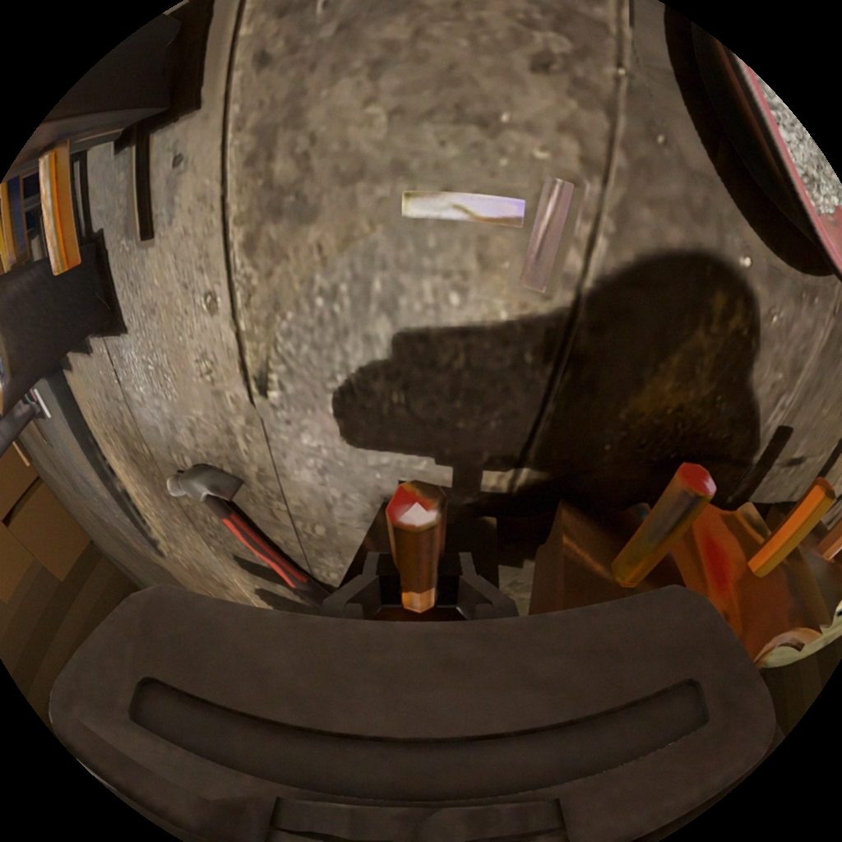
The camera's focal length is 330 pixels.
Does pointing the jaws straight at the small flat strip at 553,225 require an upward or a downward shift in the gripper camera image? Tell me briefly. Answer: In the picture, up.
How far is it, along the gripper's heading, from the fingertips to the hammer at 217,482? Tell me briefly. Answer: 11.4 centimeters in the pointing direction.
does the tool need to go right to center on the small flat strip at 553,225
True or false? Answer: true
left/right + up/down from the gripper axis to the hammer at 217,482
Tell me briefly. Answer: Shift 17.8 centimeters to the left and 2.1 centimeters down.
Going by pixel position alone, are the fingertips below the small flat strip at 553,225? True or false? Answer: True.
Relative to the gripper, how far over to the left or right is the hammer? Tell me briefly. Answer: Around 17.8 centimeters to the left.
